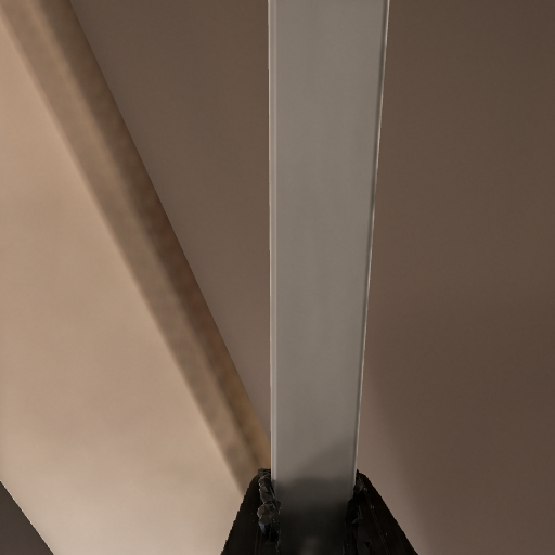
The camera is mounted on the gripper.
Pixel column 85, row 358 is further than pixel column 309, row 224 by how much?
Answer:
I'd say 2.2 centimeters.
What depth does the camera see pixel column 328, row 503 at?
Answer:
8.2 centimeters.
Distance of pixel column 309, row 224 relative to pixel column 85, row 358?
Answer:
Looks like 4.6 centimeters.
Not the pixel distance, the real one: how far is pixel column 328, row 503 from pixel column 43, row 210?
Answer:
They're about 6.2 centimeters apart.
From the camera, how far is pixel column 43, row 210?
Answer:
Its depth is about 7.8 centimeters.
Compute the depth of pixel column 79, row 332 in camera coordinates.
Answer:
Maybe 8.5 centimeters.
